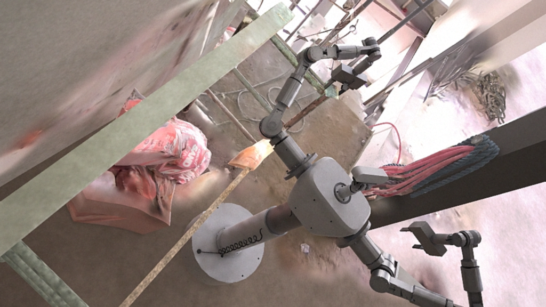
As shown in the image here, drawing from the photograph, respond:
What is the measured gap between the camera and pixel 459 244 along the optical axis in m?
1.50

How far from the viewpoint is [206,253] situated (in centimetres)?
228.5

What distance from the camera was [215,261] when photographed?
2.29 meters

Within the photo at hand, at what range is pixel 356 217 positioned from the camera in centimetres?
150.2

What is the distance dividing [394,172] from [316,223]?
1017 millimetres

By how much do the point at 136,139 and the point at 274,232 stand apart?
2.819 ft

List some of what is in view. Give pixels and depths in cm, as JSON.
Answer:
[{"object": "pale green plank", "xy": [36, 204], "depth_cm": 110.3}, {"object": "coiled blue rope", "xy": [464, 160], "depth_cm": 205.5}, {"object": "orange sack", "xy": [243, 159], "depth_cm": 209.6}]

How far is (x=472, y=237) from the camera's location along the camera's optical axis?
149.7 cm

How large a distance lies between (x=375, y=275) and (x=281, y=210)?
1.661 ft

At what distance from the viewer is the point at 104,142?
1.27m

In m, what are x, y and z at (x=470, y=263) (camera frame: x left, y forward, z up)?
(-0.792, 1.486, -0.440)

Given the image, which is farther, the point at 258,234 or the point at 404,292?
the point at 258,234

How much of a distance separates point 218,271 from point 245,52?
133.0cm

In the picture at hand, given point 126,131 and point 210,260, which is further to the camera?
point 210,260

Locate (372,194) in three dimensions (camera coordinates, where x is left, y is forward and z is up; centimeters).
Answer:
(-68.4, 254.3, -28.4)

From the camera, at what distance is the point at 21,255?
42.68 inches

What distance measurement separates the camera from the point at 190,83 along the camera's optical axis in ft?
5.05

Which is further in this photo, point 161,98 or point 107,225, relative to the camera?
point 107,225
